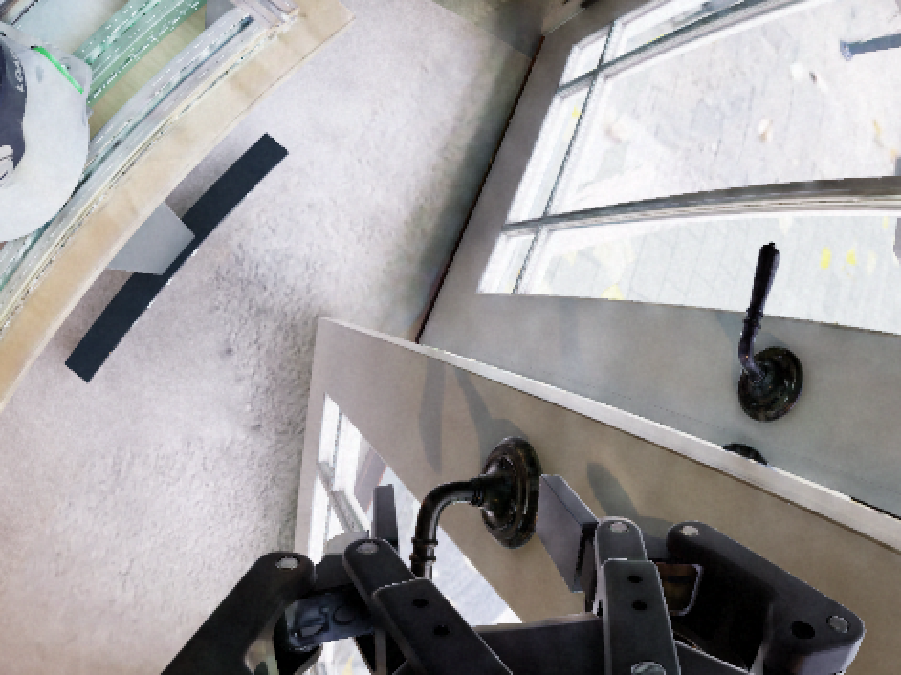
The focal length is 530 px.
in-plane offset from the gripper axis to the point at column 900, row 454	right 0.337 metres and down 0.019 metres
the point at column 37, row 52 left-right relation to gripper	left
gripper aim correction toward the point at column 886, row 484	right 0.327 metres and down 0.041 metres
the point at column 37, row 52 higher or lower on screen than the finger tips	higher
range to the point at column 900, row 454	0.241 metres
